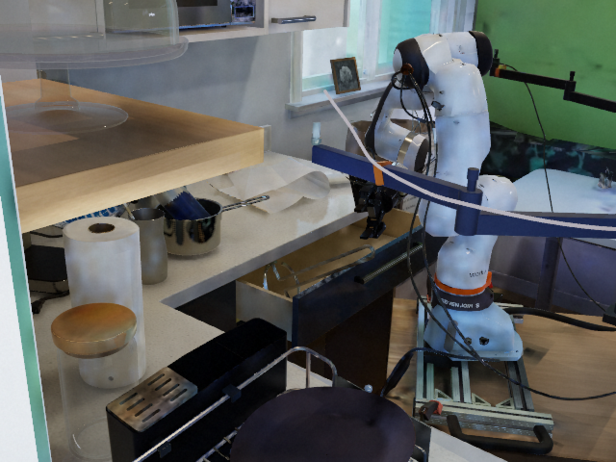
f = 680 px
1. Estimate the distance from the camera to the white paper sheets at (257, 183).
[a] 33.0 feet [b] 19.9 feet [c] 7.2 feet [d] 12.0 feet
c
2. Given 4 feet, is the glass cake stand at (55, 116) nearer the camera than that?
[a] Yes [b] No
a
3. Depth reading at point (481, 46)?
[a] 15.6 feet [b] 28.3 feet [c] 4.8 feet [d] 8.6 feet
c
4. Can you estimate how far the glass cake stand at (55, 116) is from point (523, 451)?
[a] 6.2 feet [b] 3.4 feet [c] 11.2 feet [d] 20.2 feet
b
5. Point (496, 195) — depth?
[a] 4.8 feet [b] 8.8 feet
a
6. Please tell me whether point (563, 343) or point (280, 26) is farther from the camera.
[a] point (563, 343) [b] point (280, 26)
b
